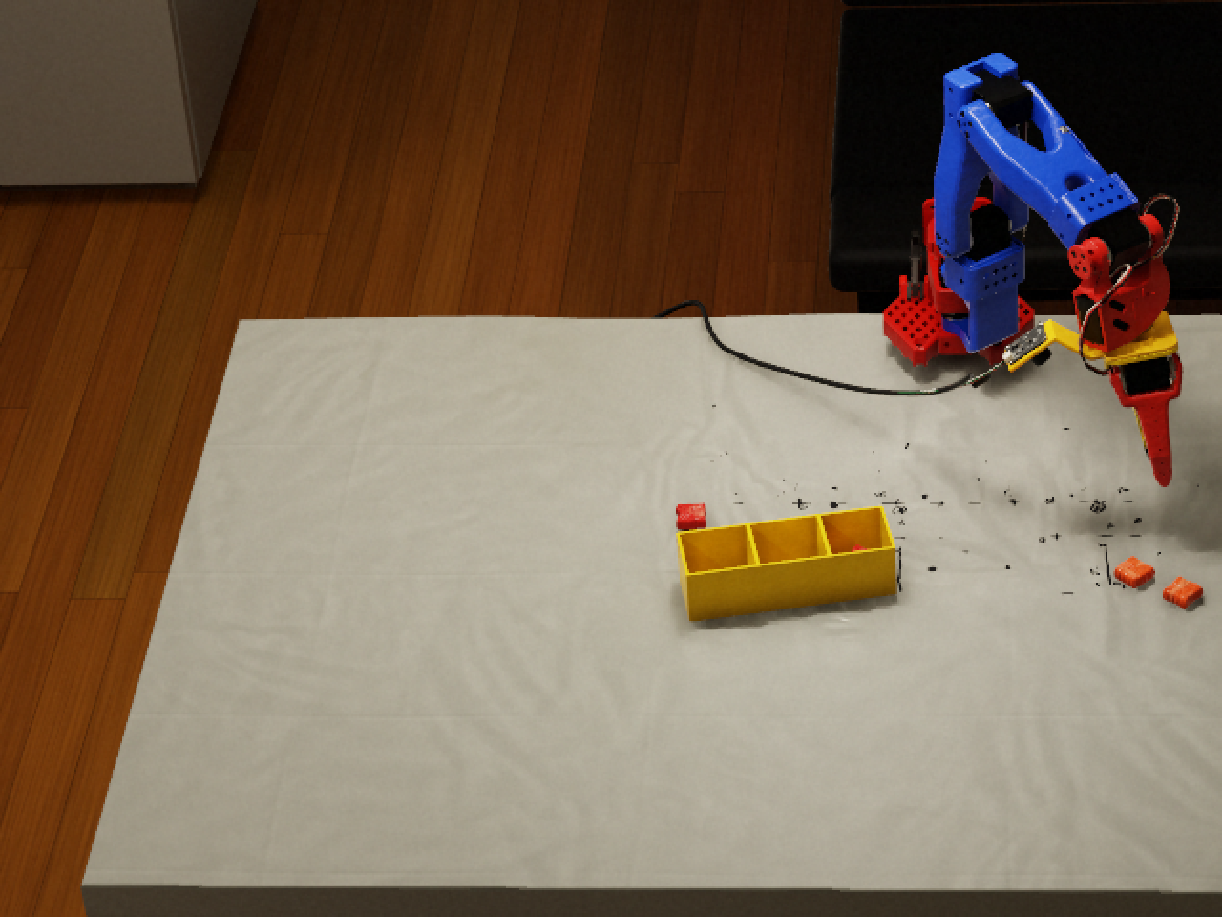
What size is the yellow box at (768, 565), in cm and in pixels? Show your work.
Actual size: about 14.7 cm
Edge pixels: (679, 577), (895, 549)
Size in pixels = sqrt((895 - 679)^2 + (577 - 549)^2) = 218 px
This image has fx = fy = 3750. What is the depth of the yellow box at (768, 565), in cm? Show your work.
Distance from the camera = focal length * actual size / size in pixels = 3750 * 14.7 / 218 = 252.9 cm
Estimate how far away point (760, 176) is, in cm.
438.1
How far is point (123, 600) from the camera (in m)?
3.817
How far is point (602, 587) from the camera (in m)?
2.574
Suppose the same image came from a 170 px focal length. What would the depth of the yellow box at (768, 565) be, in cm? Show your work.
Distance from the camera = focal length * actual size / size in pixels = 170 * 14.7 / 218 = 11.5 cm
